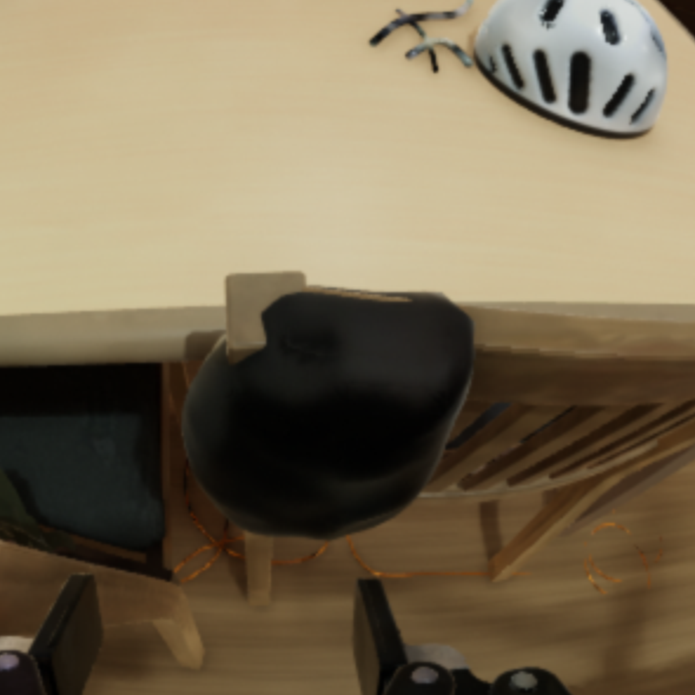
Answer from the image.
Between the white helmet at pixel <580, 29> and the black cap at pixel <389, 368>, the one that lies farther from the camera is the white helmet.
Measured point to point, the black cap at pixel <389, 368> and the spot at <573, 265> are 24 cm apart.
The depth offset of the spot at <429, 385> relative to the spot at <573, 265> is -19 cm.
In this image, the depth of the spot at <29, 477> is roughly 58 cm.
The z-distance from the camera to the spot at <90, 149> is 41 cm.
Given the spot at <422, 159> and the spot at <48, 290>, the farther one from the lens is the spot at <422, 159>.
